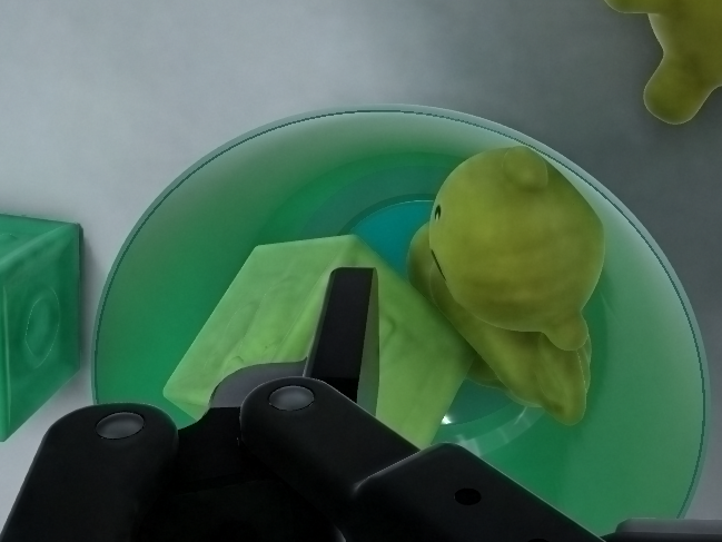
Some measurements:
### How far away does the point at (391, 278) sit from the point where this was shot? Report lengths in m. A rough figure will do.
0.27 metres

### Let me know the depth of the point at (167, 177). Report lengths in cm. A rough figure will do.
32 centimetres

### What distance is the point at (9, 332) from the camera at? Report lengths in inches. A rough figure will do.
12 inches

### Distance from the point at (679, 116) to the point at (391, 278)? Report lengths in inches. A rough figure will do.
3 inches

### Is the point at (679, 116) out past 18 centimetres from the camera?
Yes

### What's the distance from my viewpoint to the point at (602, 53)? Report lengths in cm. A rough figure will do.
29 centimetres

